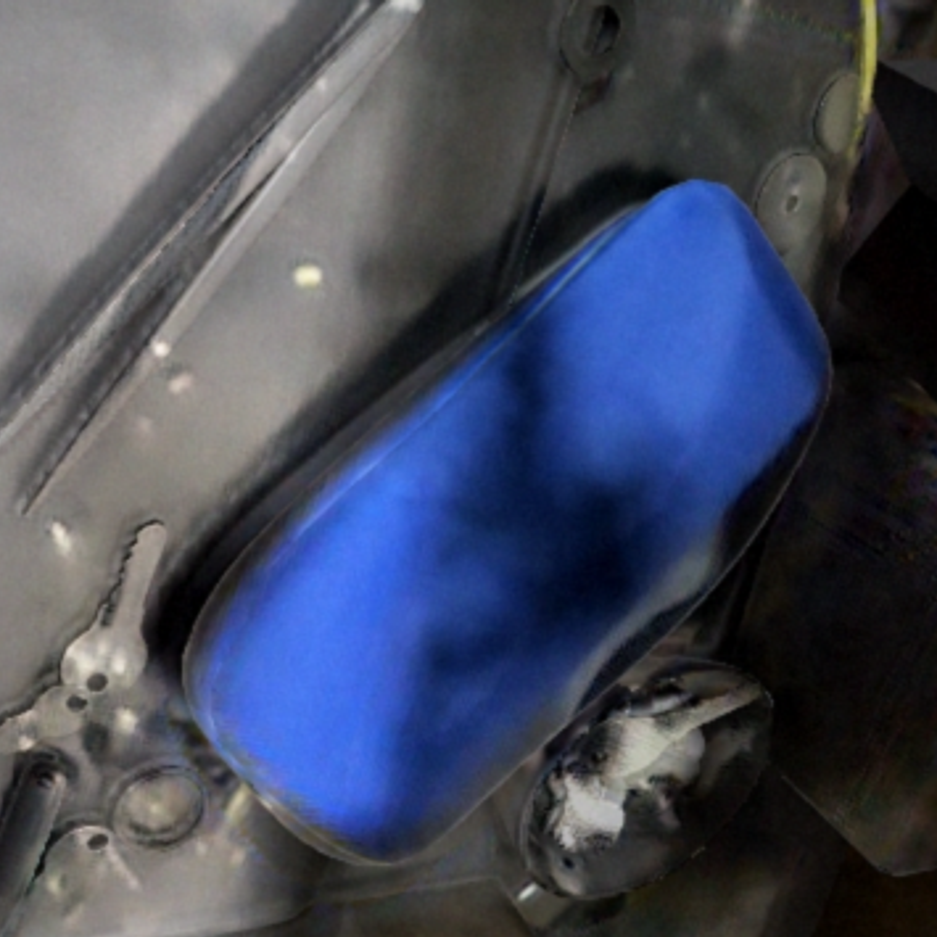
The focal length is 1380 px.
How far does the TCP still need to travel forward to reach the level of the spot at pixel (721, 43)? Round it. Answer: Approx. 18 cm.
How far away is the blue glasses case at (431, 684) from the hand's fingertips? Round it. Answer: Approximately 19 cm.
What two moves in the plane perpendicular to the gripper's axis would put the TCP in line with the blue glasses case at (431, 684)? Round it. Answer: You'd move 3 cm to the right and 15 cm down.
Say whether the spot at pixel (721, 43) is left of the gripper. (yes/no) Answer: No
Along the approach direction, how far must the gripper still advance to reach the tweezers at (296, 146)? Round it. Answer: 13 cm or so.
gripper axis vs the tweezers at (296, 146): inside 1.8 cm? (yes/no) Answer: No
